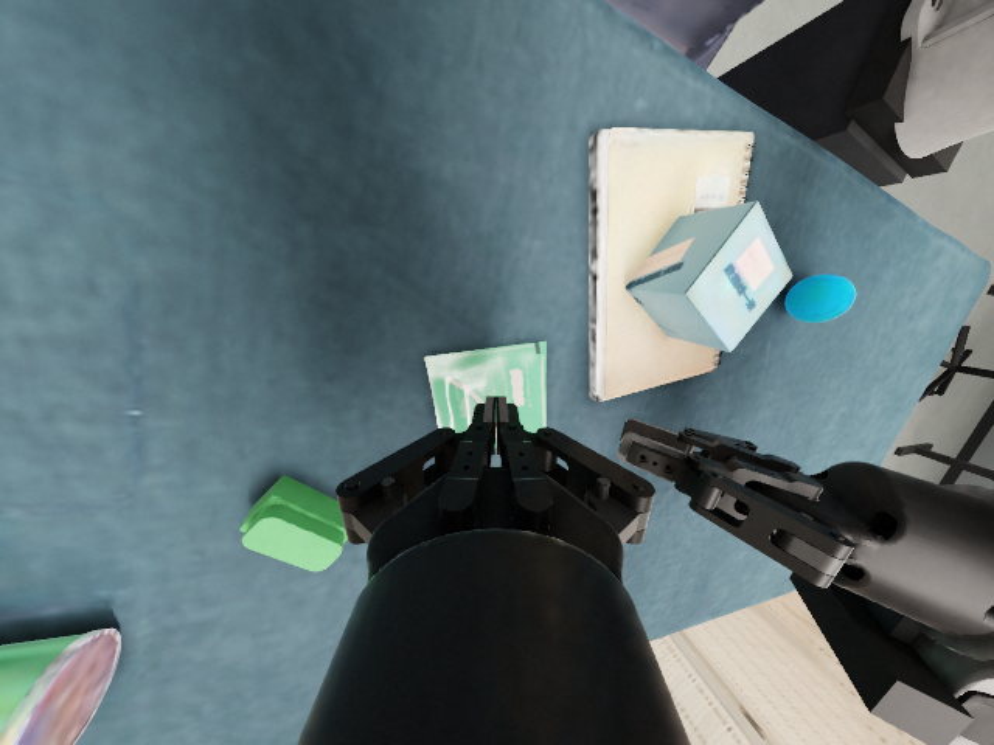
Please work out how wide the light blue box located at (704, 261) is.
Approximately 9.5 centimeters
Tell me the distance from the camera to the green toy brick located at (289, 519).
Approximately 19.0 centimeters
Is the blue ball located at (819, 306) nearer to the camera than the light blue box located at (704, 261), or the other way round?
The light blue box
